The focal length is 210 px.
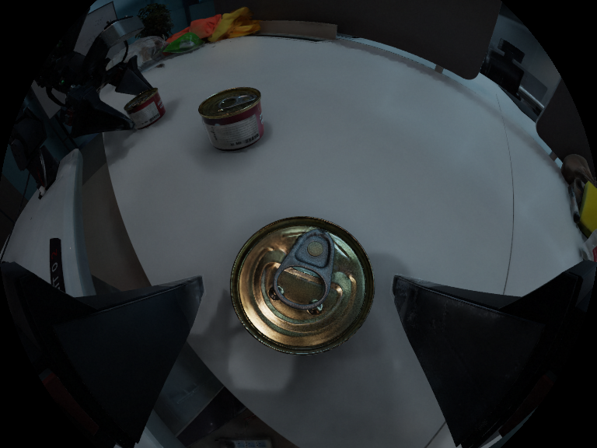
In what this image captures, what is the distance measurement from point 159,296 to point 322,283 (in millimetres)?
59

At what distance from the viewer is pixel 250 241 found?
0.081m

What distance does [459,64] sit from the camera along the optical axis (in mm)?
297

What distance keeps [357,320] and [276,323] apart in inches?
1.17

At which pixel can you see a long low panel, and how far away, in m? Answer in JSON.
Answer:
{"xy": [308, 27], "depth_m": 0.466}

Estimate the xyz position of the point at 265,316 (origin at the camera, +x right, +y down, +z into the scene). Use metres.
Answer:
(-0.012, 0.033, 0.070)

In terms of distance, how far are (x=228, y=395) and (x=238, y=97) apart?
2.604ft

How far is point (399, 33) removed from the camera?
1.127 feet

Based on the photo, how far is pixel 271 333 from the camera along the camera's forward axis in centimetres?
6.6

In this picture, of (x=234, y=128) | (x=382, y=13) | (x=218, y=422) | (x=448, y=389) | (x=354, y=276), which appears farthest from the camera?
(x=218, y=422)

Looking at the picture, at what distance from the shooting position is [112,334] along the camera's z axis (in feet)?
0.107

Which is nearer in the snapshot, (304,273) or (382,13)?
(304,273)

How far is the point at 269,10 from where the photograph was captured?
0.499 m

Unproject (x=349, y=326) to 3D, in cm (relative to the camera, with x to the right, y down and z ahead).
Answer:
(1.8, 3.7, 6.7)

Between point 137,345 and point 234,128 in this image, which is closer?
point 137,345

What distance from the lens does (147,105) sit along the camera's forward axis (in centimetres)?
18.4

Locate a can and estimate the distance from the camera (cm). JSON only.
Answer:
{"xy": [280, 296], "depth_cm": 7.2}

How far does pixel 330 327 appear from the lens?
68mm

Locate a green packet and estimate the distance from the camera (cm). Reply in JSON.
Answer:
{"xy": [190, 37], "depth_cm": 44.8}

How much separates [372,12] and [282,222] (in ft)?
2.208
